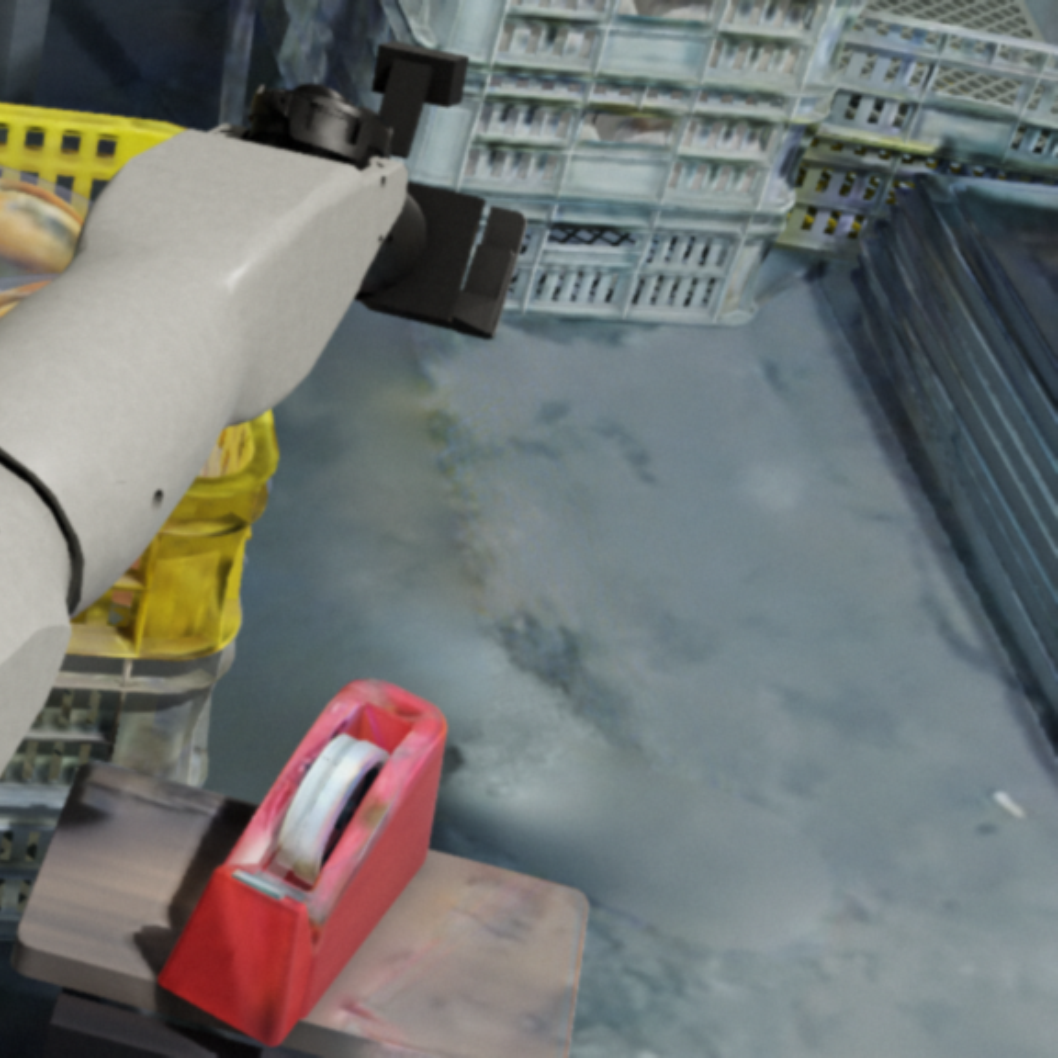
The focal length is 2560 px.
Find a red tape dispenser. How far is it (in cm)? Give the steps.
Location: (322, 840)
Opposite edges: (217, 1017), (429, 703)
Apparent size = √((429 − 217)² + (1017 − 703)²) = 379 px
Real size ≈ 22.2 cm
Distance = focal length × real size / apparent size = 2560 × 22.2 / 379 = 150.0 cm
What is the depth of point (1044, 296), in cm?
240.2
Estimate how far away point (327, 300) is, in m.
1.128
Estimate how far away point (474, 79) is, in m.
2.304
